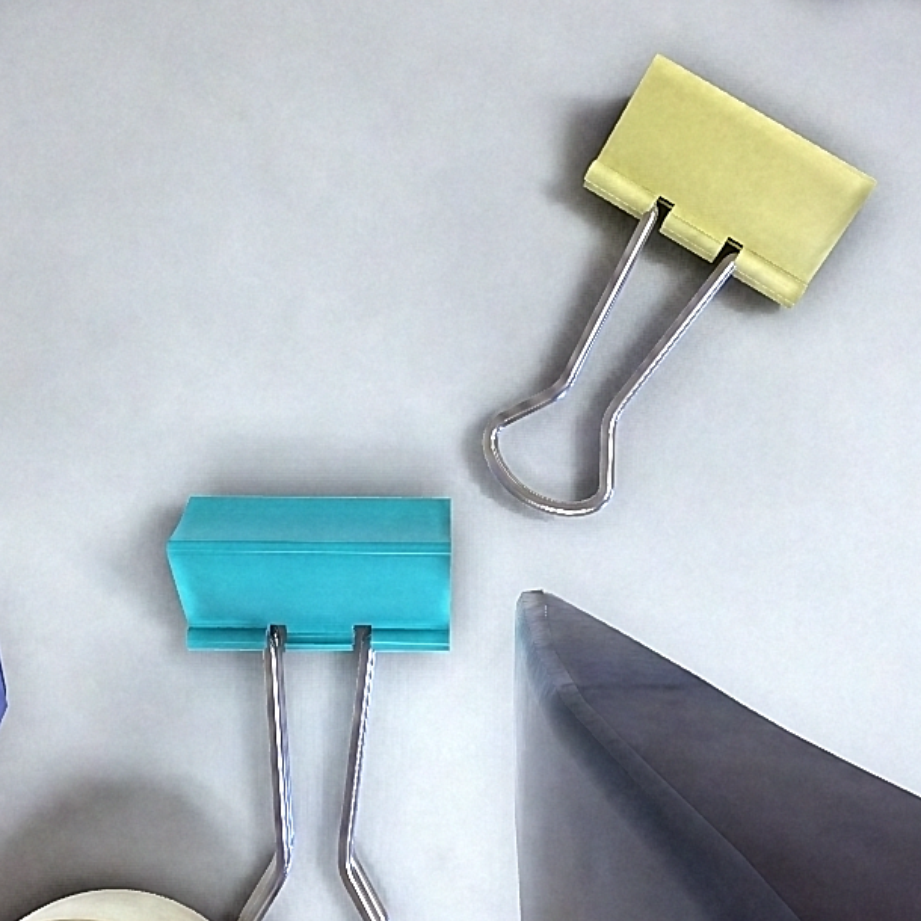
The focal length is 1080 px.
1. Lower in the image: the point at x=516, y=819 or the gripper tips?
In the image, the point at x=516, y=819 appears lower than the gripper tips.
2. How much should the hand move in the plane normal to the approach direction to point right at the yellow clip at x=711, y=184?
It's 4.2 cm right and 3.2 cm up.
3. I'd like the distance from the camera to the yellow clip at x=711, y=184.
Around 11.4 cm.
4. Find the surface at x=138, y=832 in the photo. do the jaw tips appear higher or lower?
The jaw tips are higher in the photo.
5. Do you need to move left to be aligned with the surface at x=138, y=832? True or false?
true
